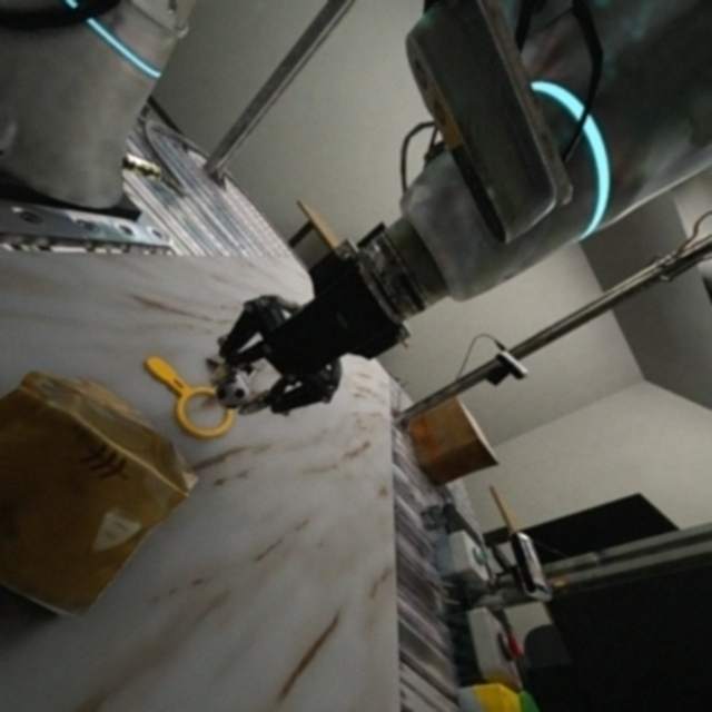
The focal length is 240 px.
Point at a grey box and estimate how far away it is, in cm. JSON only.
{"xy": [468, 555], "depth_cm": 46.6}
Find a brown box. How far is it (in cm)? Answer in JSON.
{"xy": [436, 431], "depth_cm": 75.5}
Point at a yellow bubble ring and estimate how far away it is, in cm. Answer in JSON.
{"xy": [162, 367], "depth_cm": 26.1}
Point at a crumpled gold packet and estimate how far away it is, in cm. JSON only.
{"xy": [75, 501], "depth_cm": 13.2}
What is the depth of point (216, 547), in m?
0.21
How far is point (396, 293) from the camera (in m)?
0.17
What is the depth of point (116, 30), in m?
0.19
